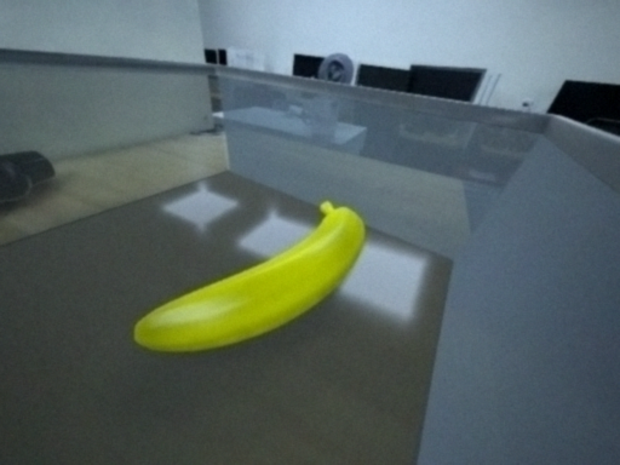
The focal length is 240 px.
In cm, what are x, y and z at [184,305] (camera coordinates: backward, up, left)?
(-10.8, -3.3, 5.7)

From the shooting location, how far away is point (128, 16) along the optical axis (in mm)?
298

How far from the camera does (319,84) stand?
0.191 metres

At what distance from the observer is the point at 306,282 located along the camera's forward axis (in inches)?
4.89

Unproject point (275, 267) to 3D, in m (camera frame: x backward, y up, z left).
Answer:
(-0.123, -0.018, 0.018)

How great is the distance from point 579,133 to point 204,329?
16.9cm

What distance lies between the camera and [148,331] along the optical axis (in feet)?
0.344

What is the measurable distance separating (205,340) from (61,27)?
376 mm

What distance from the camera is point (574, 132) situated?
0.094 metres

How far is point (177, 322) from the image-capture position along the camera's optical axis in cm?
10.5

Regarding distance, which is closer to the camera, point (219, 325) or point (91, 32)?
point (219, 325)

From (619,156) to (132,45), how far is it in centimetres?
46.0

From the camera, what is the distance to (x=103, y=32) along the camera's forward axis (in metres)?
0.283

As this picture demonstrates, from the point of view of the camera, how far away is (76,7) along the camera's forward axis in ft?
0.848

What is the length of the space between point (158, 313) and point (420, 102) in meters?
0.197

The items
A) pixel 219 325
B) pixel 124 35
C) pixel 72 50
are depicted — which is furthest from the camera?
pixel 124 35

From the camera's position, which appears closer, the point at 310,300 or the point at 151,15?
the point at 310,300

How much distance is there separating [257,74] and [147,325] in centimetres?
21.7

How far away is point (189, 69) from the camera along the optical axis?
0.725 ft

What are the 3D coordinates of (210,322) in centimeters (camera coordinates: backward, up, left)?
(-10.6, -4.0, 4.5)

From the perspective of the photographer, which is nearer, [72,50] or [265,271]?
[265,271]

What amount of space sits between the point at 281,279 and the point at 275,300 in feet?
0.036

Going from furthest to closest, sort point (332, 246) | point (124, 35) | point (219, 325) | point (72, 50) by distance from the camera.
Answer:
point (124, 35) > point (72, 50) > point (332, 246) > point (219, 325)
